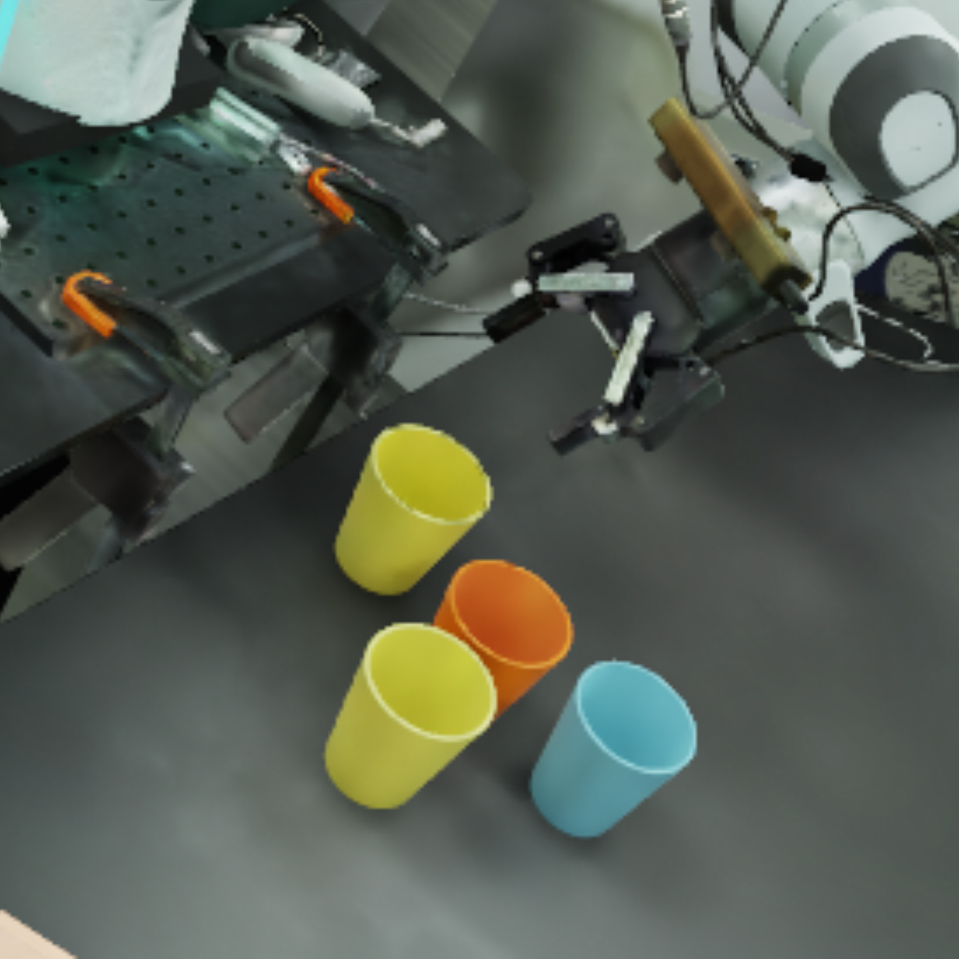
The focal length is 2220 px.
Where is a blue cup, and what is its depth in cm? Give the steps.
Pixel: (589, 775)
Endpoints: (542, 811), (668, 686)
Apparent span = sqrt((668 - 542)^2 + (811 - 686)^2) = 177 px
Actual span ≈ 10.2 cm
Depth = focal length * actual span / apparent span = 2220 * 10.2 / 177 = 127.9 cm
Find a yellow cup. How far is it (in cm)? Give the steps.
Pixel: (449, 484)
Endpoints: (383, 594), (447, 434)
Apparent span = sqrt((447 - 383)^2 + (594 - 434)^2) = 172 px
Actual span ≈ 10.4 cm
Depth = focal length * actual span / apparent span = 2220 * 10.4 / 172 = 134.2 cm
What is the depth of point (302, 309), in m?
1.351
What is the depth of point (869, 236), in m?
1.319
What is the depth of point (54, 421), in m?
1.181
